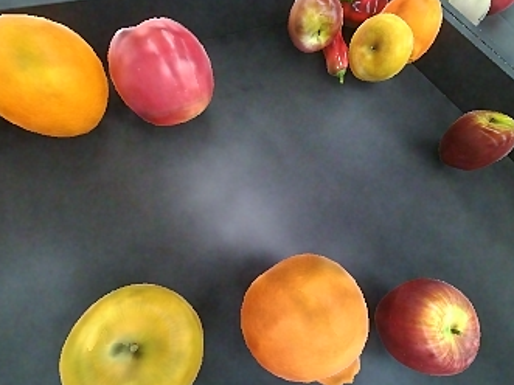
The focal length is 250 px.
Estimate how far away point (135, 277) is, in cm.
23.0
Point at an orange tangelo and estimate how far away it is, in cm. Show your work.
Location: (300, 305)
Edges: (242, 305), (367, 331)
Apparent size = √((367 - 242)² + (331 - 305)²) = 128 px
Physical size ≈ 8.9 cm
Depth = focal length · physical size / apparent size = 250 · 8.9 / 128 = 17.4 cm
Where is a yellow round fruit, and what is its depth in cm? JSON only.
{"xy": [381, 34], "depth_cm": 34.0}
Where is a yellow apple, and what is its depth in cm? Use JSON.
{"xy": [123, 357], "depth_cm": 14.8}
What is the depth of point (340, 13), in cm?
35.3
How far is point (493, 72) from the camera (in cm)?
40.0
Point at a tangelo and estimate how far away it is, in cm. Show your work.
Location: (72, 101)
Edges: (7, 119), (51, 21)
Apparent size = √((51 - 7)² + (119 - 21)²) = 107 px
Physical size ≈ 8.7 cm
Depth = focal length · physical size / apparent size = 250 · 8.7 / 107 = 20.3 cm
